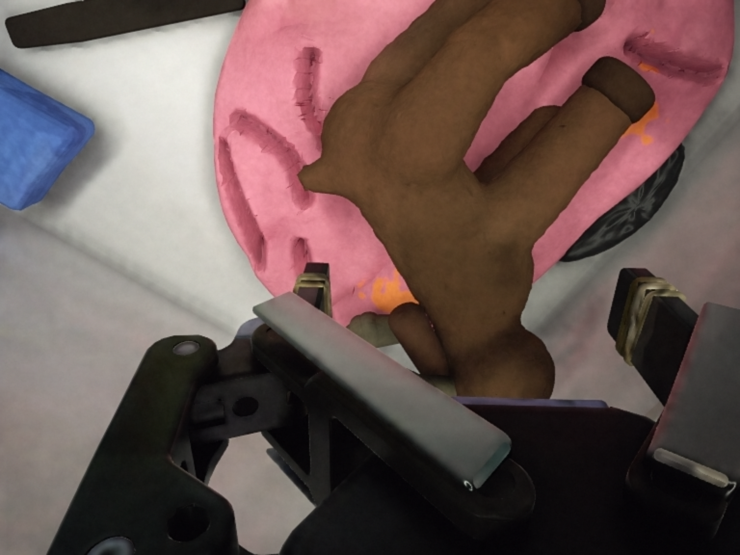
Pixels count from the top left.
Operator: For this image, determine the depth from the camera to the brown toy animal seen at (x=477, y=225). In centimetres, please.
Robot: Depth: 19 centimetres.
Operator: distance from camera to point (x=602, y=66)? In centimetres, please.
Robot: About 19 centimetres from the camera.
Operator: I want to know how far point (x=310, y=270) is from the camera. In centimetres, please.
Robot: Around 15 centimetres.
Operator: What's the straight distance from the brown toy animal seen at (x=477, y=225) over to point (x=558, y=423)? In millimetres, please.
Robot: approx 106 millimetres
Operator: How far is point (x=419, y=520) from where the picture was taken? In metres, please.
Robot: About 0.07 metres.
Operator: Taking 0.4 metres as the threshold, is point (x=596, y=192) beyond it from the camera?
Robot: No
